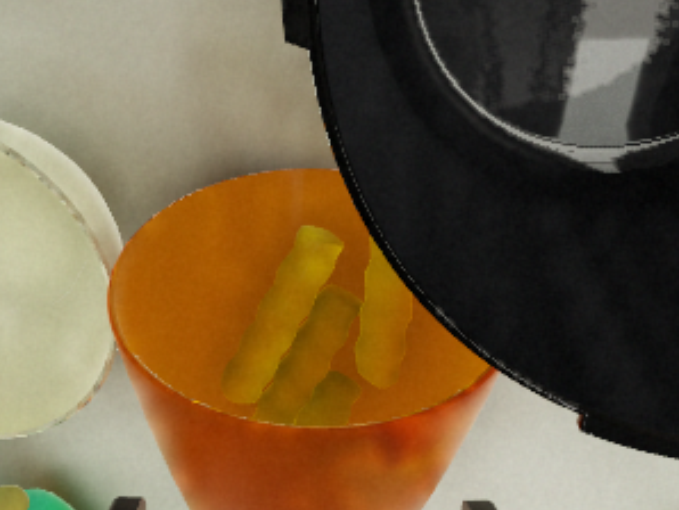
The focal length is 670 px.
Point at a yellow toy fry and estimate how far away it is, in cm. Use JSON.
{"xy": [308, 338], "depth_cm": 16.8}
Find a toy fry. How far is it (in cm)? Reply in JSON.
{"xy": [263, 356], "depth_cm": 16.5}
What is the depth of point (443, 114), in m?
0.150
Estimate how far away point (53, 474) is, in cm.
21.9
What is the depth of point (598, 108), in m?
0.147
